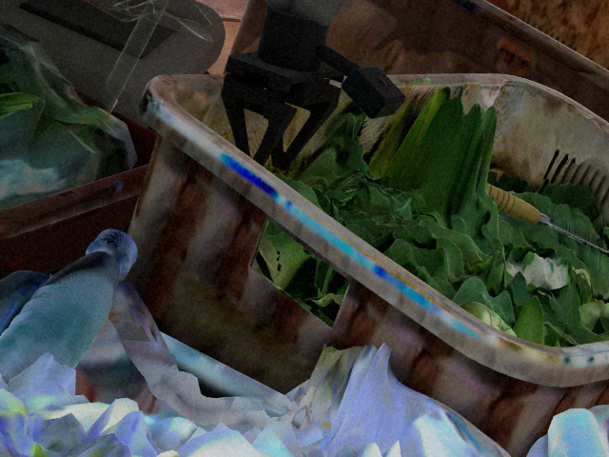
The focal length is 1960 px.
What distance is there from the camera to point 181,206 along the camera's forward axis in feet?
5.44

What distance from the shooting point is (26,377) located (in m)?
1.38

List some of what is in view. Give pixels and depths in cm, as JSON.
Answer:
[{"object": "knife", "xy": [503, 201], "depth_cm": 201.5}]

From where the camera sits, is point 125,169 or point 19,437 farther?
point 125,169

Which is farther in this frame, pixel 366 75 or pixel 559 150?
pixel 559 150

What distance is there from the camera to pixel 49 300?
1.46 m

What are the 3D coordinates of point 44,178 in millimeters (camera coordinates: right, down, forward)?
(-233, -45, 1754)

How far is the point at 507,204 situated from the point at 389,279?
1.756 feet

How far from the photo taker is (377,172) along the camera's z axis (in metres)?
2.00

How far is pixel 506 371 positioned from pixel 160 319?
0.35 meters

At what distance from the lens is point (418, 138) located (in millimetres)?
1972

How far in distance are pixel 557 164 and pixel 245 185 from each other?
66.1 centimetres

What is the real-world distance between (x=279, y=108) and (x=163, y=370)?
263mm

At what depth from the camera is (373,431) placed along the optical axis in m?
1.49

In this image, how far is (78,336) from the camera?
4.784 ft

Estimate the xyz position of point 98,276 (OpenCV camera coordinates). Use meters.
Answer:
(-0.158, 0.037, 1.505)

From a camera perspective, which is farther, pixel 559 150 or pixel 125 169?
pixel 559 150

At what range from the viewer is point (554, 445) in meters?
1.40
